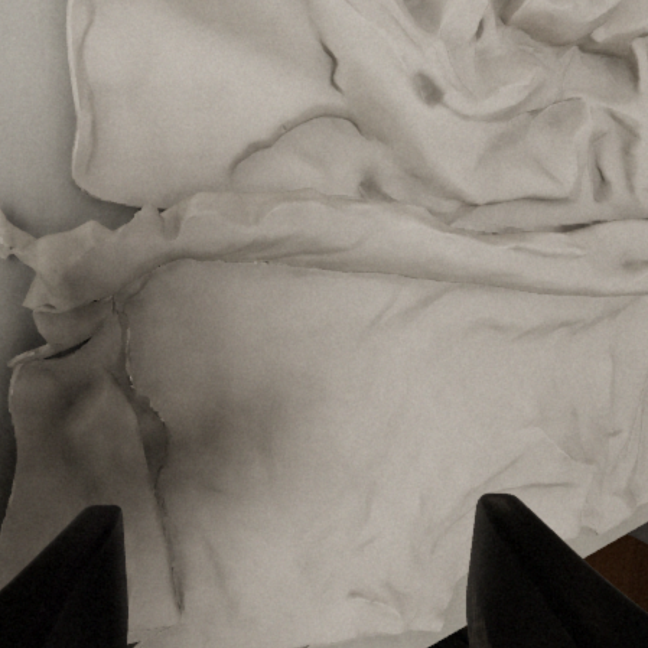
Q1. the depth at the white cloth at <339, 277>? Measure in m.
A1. approx. 0.306 meters

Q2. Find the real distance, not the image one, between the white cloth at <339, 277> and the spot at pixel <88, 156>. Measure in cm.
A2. approx. 11.2 centimeters

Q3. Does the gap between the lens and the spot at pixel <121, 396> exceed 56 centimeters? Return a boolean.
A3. false

